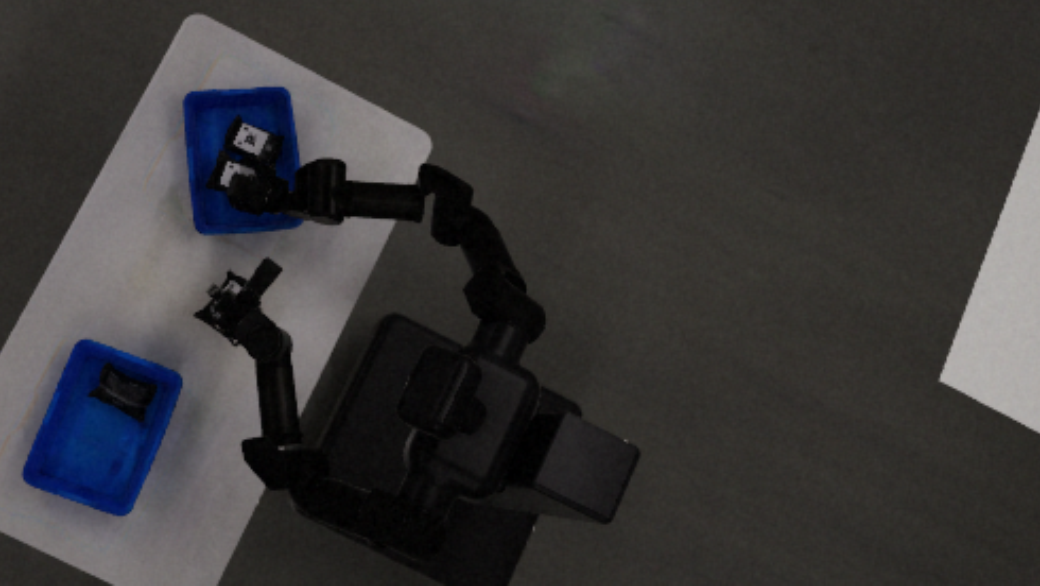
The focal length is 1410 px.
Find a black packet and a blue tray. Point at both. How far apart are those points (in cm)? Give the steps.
Black packet: pixel (264, 149), depth ≈ 314.4 cm
Blue tray: pixel (113, 453), depth ≈ 301.2 cm
Offset in the image plane ≈ 72.1 cm
Depth offset = 314.4 − 301.2 = 13.2 cm
Straight-line distance = √(offset in the image plane² + depth offset²) = √(72.1² + 13.2²) = 73.3 cm
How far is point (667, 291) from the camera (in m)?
4.14
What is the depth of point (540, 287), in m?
4.06
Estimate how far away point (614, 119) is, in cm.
419.3
